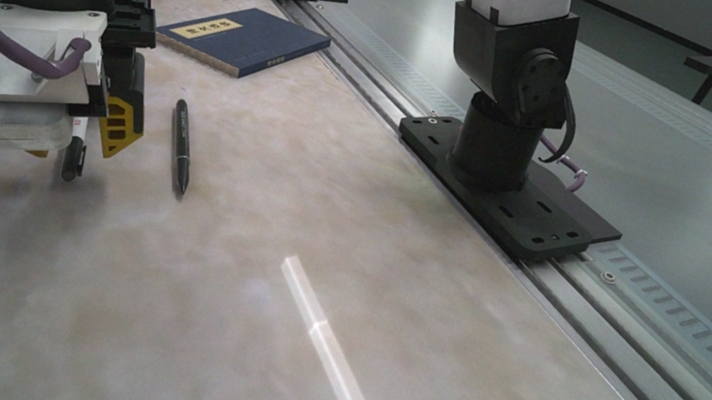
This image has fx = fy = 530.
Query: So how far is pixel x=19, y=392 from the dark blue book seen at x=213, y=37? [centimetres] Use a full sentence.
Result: The straight-line distance between pixel x=19, y=392 and the dark blue book seen at x=213, y=37 is 44.6 centimetres.
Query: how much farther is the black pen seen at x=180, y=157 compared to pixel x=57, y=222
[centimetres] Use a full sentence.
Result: Measured from the camera, the black pen seen at x=180, y=157 sits behind pixel x=57, y=222 by 6.7 centimetres.
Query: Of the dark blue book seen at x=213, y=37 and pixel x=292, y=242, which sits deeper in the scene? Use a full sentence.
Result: Out of the dark blue book seen at x=213, y=37 and pixel x=292, y=242, the one further from the camera is the dark blue book seen at x=213, y=37.
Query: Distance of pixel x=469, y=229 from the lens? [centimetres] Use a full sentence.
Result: Measured from the camera, pixel x=469, y=229 is 40.9 centimetres away.
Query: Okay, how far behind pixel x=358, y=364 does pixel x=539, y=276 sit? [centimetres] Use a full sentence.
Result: The distance from the camera to pixel x=539, y=276 minus the distance to pixel x=358, y=364 comes out to 9.6 centimetres.
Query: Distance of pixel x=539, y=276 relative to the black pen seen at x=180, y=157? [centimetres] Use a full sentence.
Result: Measured in 3D, the distance from the black pen seen at x=180, y=157 to pixel x=539, y=276 is 27.1 centimetres.
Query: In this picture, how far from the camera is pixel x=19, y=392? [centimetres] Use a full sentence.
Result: The picture puts pixel x=19, y=392 at a depth of 23.3 centimetres.
